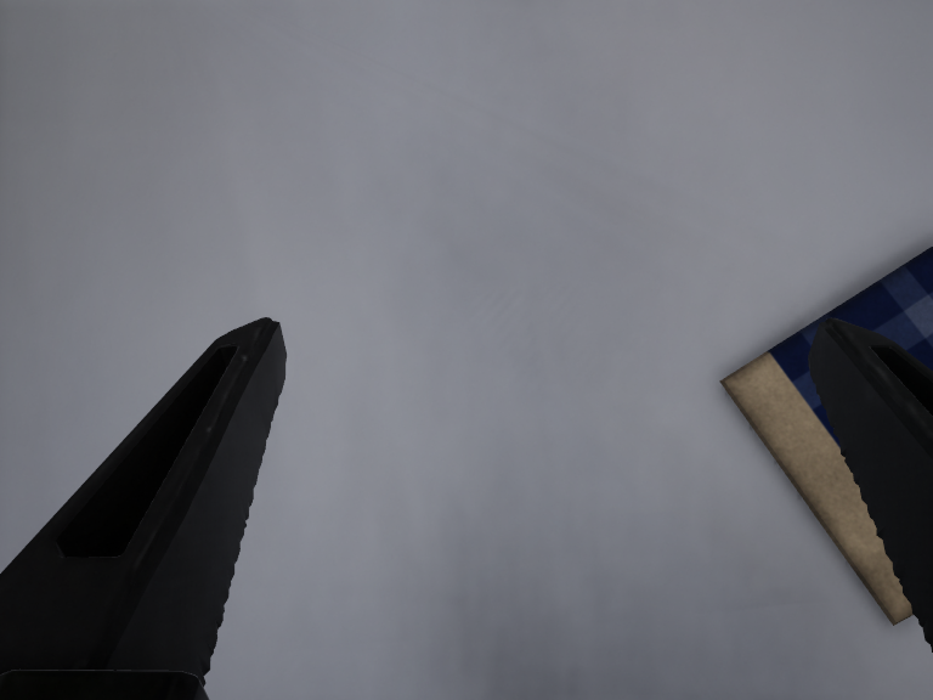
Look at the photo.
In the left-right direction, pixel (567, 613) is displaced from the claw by one inch right.
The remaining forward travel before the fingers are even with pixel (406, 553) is three inches.
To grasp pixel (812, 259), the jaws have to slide right.
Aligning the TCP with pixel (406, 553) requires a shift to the left.
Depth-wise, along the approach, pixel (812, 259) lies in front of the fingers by seven inches.
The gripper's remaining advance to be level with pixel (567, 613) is two inches.
